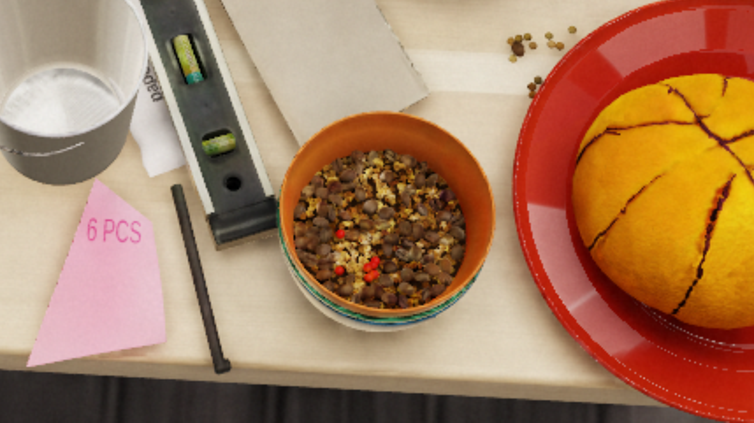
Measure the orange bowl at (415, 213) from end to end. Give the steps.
True size ≈ 11.8 cm
Endpoints: (311, 138), (462, 289)
Size in the image = √((462 − 311)² + (289 − 138)²) = 214 px
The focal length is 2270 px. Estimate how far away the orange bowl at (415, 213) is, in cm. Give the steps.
Distance = focal length × true size ÷ size in the image = 2270 × 11.8 ÷ 214 = 125.2 cm
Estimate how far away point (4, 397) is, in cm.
228.7
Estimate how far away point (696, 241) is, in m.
1.207
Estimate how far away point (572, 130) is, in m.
1.326
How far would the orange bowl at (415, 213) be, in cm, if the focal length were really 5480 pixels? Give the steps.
Distance = focal length × true size ÷ size in the image = 5480 × 11.8 ÷ 214 = 302.2 cm
